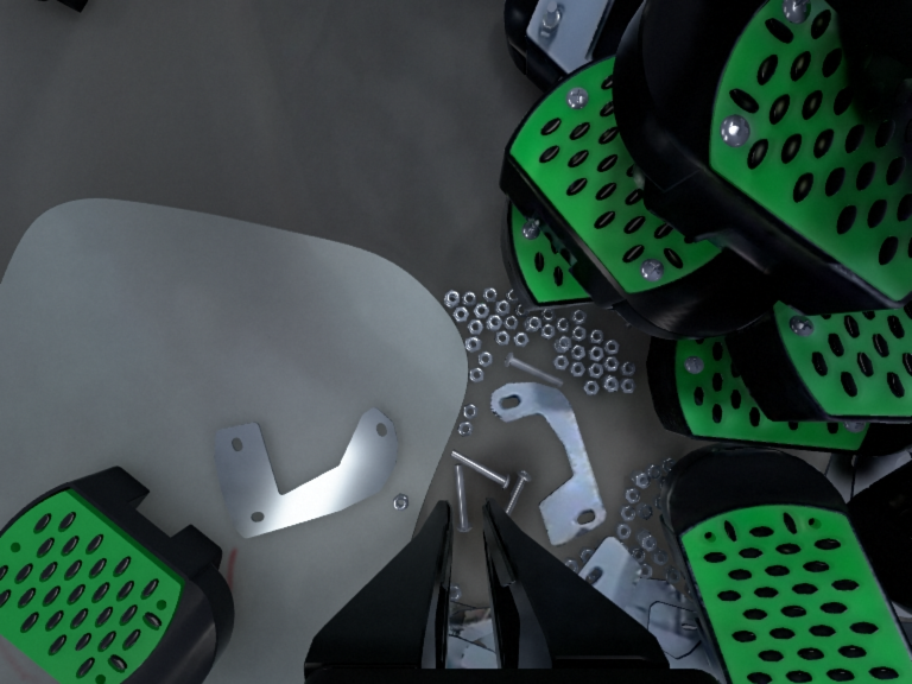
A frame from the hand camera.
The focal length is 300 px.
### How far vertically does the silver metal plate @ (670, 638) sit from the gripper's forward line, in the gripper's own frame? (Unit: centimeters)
7.1 down

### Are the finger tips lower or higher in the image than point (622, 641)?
Higher

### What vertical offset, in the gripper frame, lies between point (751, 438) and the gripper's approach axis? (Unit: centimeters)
3.4 up

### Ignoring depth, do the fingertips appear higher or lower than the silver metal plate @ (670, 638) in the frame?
Higher

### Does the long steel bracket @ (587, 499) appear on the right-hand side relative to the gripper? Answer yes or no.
Yes

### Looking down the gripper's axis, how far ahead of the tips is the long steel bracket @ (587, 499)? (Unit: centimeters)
2.0

